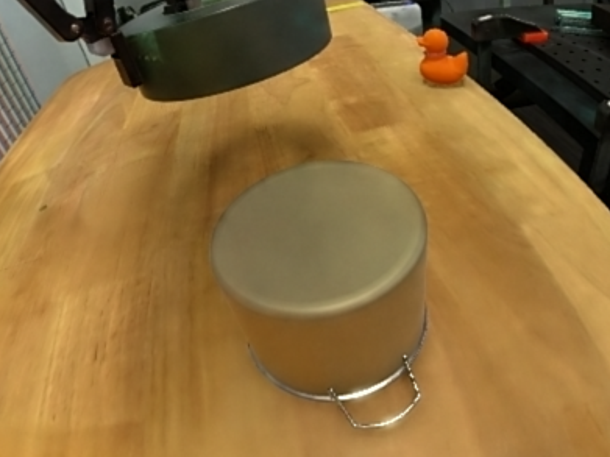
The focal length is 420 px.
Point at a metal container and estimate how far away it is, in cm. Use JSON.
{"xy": [337, 273], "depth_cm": 14.9}
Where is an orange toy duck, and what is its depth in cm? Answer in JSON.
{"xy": [437, 58], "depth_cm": 36.3}
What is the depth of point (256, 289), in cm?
15.2
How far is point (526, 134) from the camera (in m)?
0.29
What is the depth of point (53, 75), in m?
1.51
